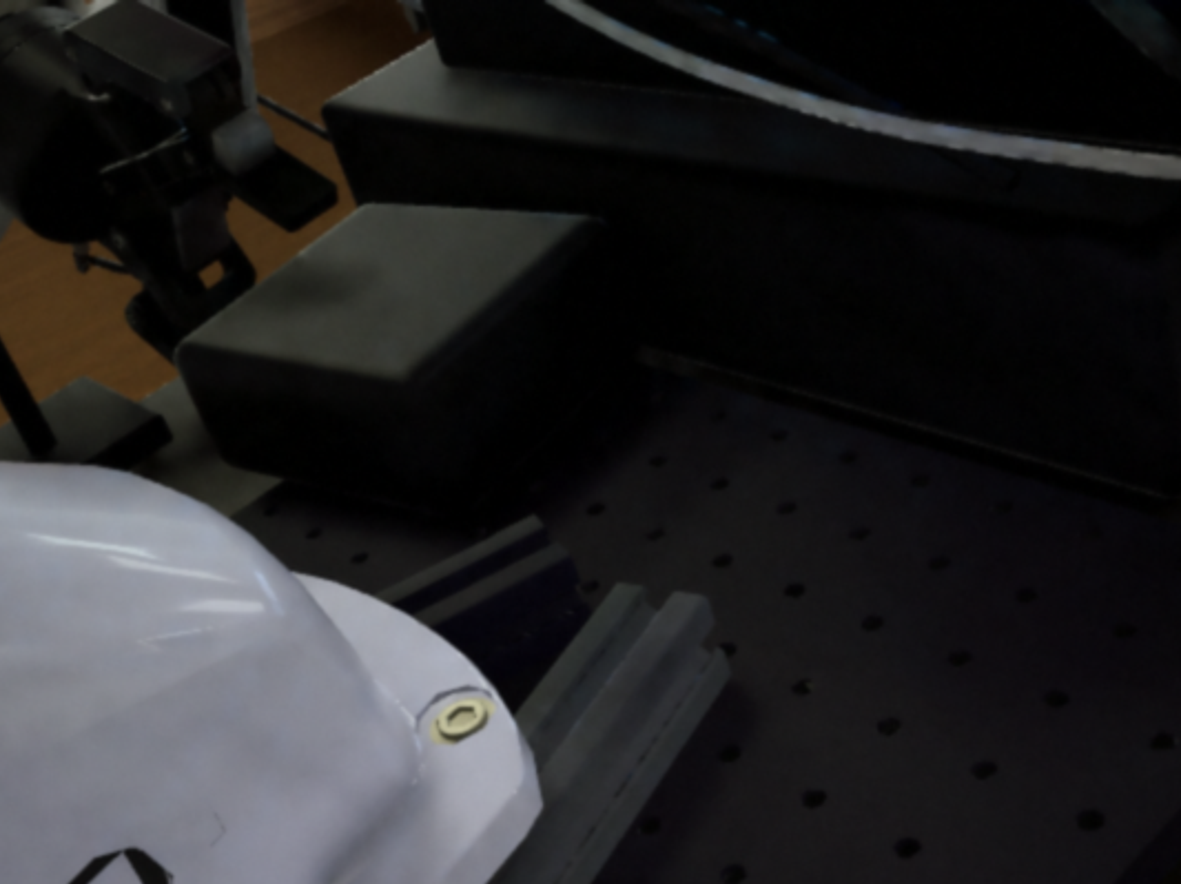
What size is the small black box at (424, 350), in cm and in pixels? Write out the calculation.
Real size ≈ 13.4 cm
Endpoints: (261, 473), (600, 219)
Apparent size = sqrt((600 - 261)^2 + (473 - 219)^2) = 424 px
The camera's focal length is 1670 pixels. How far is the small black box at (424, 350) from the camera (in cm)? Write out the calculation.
Depth = focal length * real size / apparent size = 1670 * 13.4 / 424 = 52.8 cm
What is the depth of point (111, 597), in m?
0.279
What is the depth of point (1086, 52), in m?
0.407
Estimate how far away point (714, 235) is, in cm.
50.0
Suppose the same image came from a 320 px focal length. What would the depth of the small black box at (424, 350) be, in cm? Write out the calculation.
Depth = focal length * real size / apparent size = 320 * 13.4 / 424 = 10.1 cm
